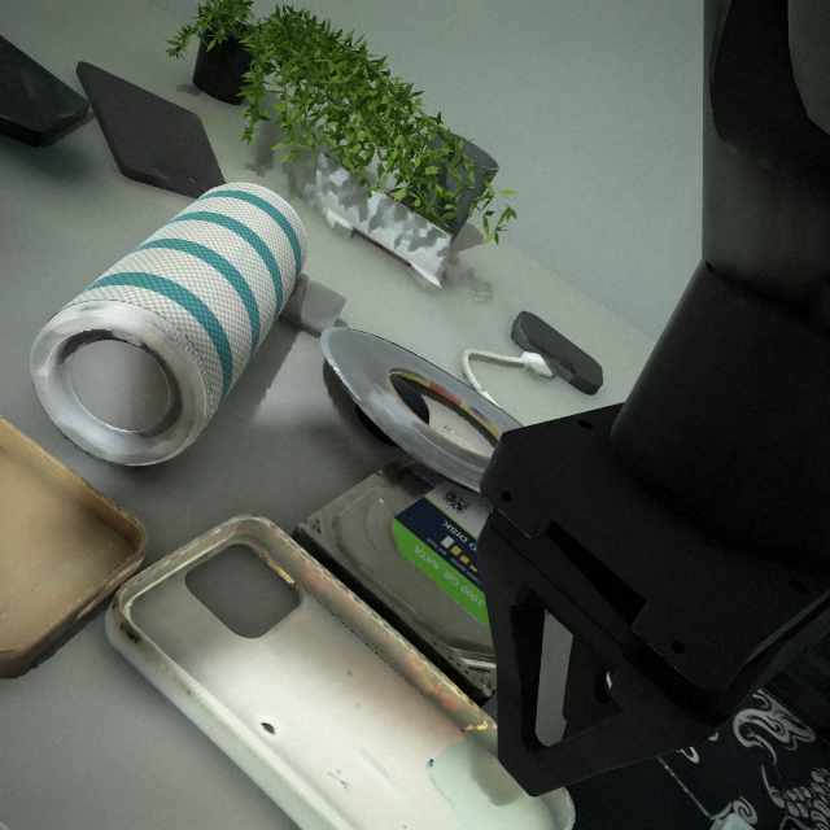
Prompt: Say which is nearer to the lens: the striped cylindrical speaker or the dark rectangular slab.
Response: the striped cylindrical speaker

Prompt: Say which is nearer to the lens: the white cable or the phone case at (335, 699).
Response: the phone case

Prompt: Given the grey tape roll and the green plant at (235, 62), return the one farther from the camera.
Response: the green plant

